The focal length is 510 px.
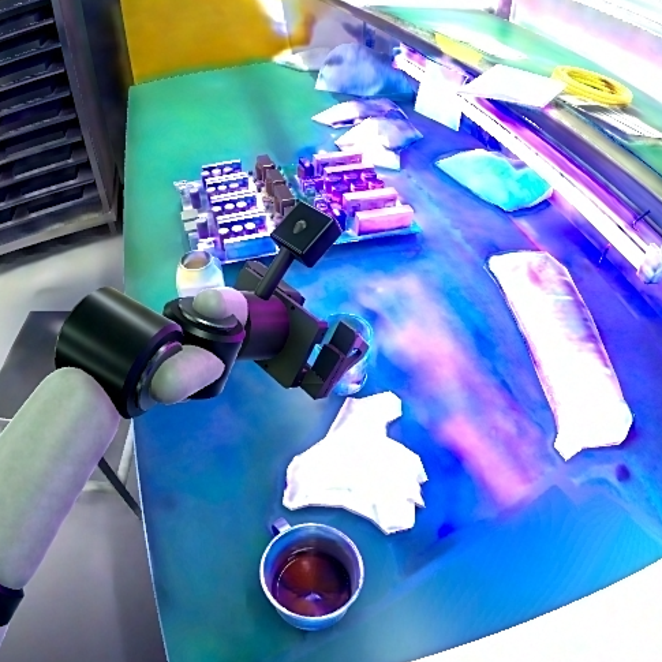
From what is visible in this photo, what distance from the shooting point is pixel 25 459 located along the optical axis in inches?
8.63

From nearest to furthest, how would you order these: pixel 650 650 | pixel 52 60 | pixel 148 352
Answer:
pixel 148 352 → pixel 650 650 → pixel 52 60

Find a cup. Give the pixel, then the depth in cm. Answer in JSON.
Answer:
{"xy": [320, 579], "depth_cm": 41.4}

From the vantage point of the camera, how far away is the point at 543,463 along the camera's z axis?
51.3cm

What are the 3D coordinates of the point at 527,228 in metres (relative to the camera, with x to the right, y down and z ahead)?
(0.342, -0.184, 0.832)

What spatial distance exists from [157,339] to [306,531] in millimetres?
223

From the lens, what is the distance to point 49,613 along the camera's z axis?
0.991m

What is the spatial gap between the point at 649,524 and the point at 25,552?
576mm

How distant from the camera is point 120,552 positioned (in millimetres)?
1128

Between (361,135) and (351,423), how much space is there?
0.681m

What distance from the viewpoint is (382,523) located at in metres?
0.457

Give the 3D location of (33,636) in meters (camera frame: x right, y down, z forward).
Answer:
(-0.745, 0.743, 0.942)

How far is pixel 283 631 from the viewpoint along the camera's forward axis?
390mm

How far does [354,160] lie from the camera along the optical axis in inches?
34.51

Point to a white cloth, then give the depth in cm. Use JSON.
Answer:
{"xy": [356, 462], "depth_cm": 49.5}

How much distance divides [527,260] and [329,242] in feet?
1.382

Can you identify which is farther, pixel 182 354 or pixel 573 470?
pixel 573 470

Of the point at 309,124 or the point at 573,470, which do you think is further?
the point at 309,124

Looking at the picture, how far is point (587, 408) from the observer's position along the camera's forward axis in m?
0.534

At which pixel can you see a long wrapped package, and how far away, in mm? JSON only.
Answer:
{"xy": [565, 350], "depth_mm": 591}
